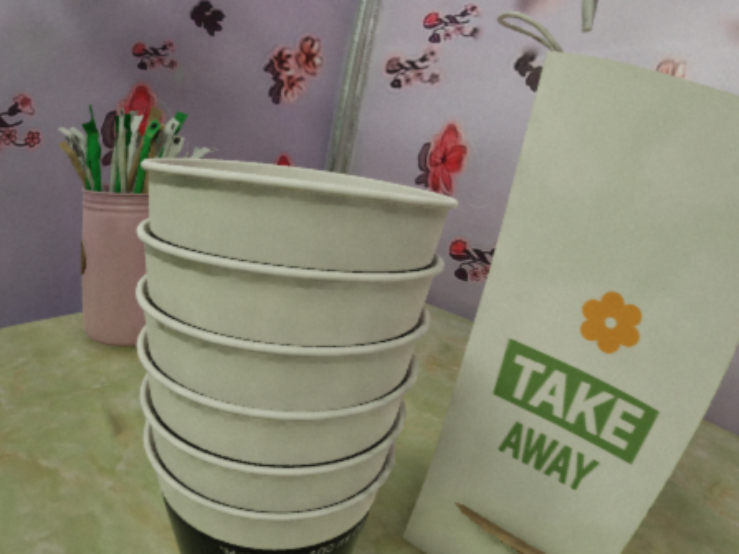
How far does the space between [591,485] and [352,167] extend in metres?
0.736

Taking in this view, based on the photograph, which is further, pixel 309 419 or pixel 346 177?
pixel 346 177

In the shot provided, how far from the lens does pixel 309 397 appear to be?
10.4cm

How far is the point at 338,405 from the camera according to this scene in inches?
4.25

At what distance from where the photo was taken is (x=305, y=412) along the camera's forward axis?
0.335 ft

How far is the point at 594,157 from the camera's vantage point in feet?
0.545

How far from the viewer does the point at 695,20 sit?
45.2 centimetres

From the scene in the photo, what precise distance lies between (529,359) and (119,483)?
250 millimetres

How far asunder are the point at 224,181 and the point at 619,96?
0.153 meters

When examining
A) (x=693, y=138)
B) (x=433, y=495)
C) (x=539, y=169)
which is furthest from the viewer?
(x=433, y=495)

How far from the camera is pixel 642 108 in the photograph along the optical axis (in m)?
0.151

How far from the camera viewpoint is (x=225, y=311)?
0.314 feet

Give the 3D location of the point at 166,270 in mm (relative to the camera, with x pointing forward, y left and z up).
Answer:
(100, 47, 3)

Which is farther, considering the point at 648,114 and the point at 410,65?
the point at 410,65

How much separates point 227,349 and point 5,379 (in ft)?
1.209

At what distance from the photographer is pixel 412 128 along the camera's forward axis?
74.9 cm

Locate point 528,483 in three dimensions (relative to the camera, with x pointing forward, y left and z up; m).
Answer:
(0.190, -0.074, -0.094)

